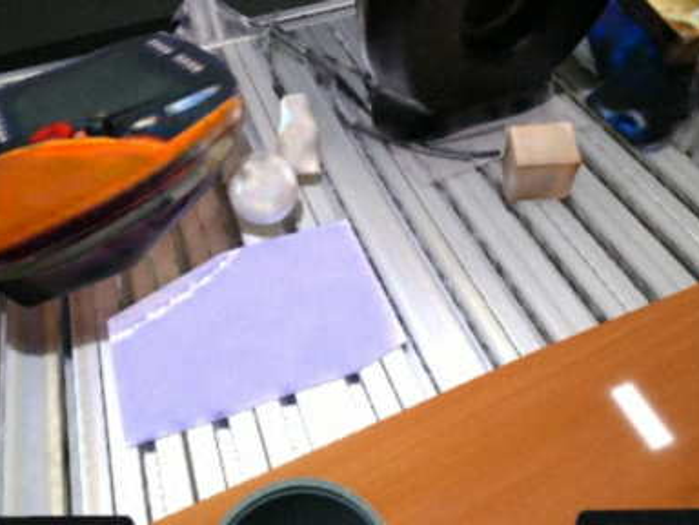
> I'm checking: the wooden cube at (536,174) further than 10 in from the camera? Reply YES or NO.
YES.
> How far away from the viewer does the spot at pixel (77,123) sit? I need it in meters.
0.380 m.
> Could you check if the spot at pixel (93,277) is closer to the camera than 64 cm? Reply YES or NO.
YES.
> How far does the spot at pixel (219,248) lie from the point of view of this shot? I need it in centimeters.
40.3 cm.
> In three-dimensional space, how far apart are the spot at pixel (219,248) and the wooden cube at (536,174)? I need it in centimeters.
25.7 cm.
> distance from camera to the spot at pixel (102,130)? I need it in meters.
0.348 m.
